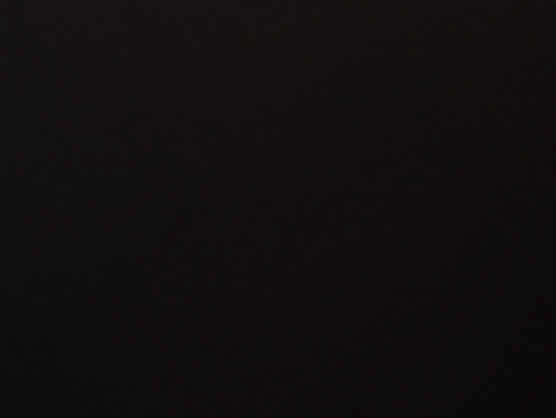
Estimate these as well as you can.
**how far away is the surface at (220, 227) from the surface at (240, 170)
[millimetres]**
5

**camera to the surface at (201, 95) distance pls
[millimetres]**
79

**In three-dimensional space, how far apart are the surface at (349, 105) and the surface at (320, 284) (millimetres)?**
17

